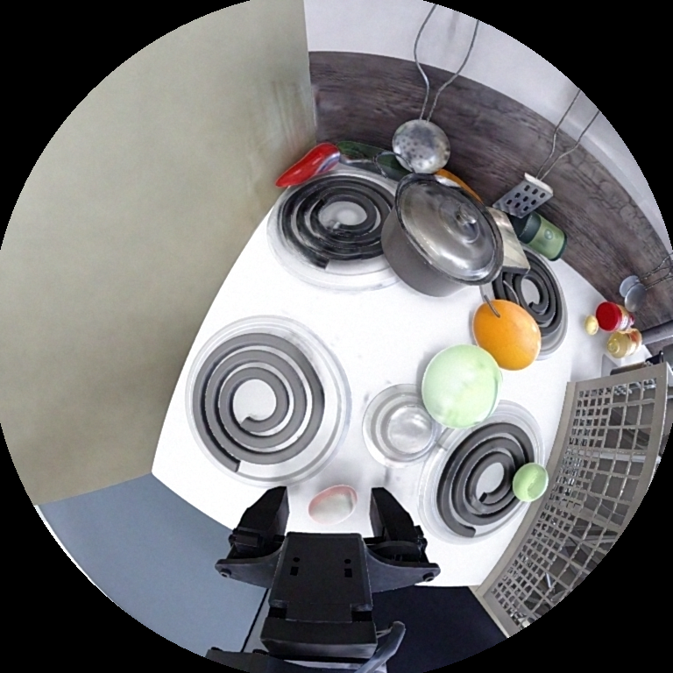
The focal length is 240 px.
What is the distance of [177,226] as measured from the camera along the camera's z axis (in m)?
0.110

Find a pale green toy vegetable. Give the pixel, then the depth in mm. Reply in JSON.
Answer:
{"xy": [457, 392], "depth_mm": 113}

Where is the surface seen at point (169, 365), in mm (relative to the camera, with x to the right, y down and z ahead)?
(-126, 22, 149)

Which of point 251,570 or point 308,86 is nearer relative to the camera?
point 251,570

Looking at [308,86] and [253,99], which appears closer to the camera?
[253,99]

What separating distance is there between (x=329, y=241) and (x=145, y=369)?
16.6 centimetres

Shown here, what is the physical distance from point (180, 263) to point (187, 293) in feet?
0.083

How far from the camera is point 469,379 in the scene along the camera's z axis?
11.1 centimetres

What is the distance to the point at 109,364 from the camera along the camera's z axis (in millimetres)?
92

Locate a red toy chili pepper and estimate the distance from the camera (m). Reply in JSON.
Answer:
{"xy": [322, 162], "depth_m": 0.175}

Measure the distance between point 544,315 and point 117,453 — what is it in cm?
36.6

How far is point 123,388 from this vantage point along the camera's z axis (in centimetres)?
10.6

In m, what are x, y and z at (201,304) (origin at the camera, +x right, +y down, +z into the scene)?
(-0.105, -0.025, 0.165)

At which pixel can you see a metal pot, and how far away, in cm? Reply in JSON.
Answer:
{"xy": [407, 269], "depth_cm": 15.2}

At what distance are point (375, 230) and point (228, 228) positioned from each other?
0.116 meters

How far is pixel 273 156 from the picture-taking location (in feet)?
0.524

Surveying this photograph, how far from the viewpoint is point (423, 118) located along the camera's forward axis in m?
0.138

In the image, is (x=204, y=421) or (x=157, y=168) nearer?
(x=157, y=168)

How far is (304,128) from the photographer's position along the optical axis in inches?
6.78

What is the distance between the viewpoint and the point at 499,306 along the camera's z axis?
0.137 m
